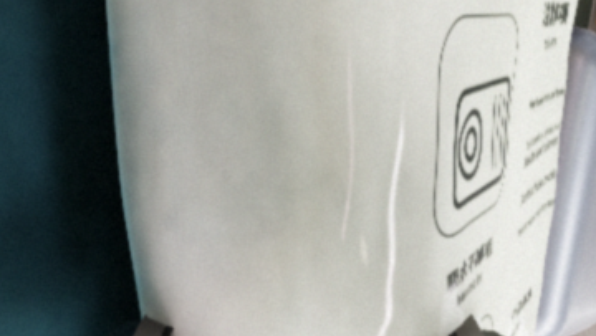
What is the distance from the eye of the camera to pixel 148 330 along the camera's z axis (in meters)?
0.134

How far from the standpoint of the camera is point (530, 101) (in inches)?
6.54

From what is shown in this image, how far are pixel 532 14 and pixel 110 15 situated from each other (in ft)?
0.276

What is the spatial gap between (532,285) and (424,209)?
0.294ft

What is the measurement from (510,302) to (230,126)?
0.093 m

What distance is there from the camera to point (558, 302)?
45.7 cm

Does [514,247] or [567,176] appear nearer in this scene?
[514,247]

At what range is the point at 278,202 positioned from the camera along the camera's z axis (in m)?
0.115

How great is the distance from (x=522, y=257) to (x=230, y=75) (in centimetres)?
9.9

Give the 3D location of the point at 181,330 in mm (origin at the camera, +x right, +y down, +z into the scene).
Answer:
(-21, 30, 134)

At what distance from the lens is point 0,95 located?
133 millimetres

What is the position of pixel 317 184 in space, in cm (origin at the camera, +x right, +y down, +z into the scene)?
(0.3, 0.3, 11.3)

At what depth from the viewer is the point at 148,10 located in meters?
0.119

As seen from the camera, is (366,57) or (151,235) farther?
(151,235)

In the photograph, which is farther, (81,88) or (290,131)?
(81,88)

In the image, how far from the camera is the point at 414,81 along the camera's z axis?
0.113 metres

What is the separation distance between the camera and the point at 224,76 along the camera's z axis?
11.5 cm

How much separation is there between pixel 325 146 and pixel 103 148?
62 millimetres

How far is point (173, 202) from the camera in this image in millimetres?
125

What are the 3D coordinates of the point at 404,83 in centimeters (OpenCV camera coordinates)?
(1.6, -1.2, 11.2)

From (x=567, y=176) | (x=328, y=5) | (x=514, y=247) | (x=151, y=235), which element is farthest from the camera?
(x=567, y=176)

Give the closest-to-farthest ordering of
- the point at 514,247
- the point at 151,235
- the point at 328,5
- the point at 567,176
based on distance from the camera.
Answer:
1. the point at 328,5
2. the point at 151,235
3. the point at 514,247
4. the point at 567,176
